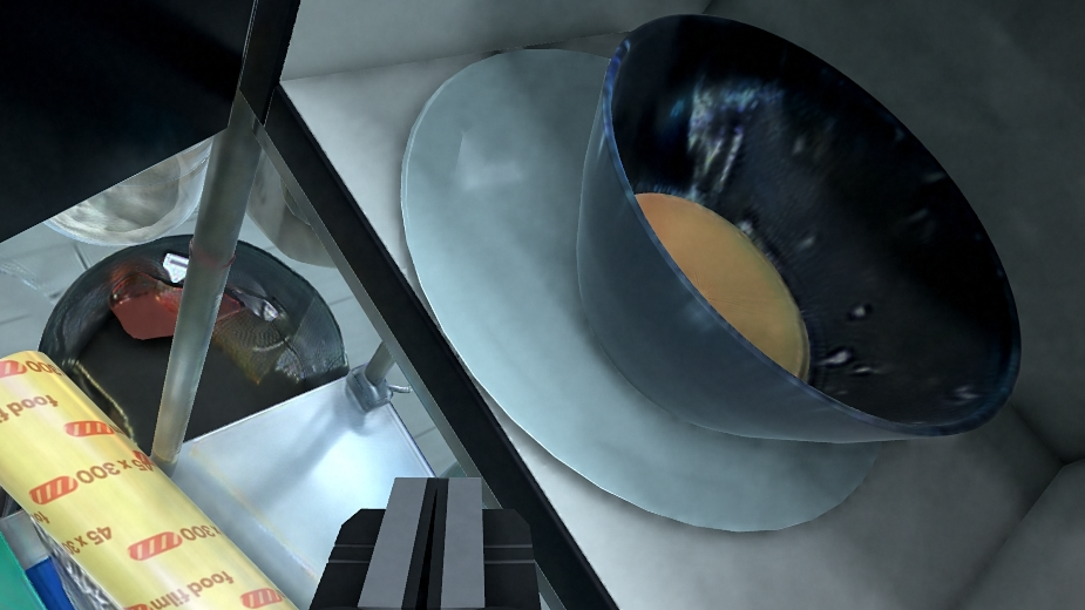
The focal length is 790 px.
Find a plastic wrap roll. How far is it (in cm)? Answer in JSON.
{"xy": [184, 583], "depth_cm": 66.0}
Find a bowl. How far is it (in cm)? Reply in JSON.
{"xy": [699, 248], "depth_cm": 32.6}
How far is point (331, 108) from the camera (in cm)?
30.7
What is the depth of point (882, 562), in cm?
30.9
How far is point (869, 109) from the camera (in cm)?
31.3
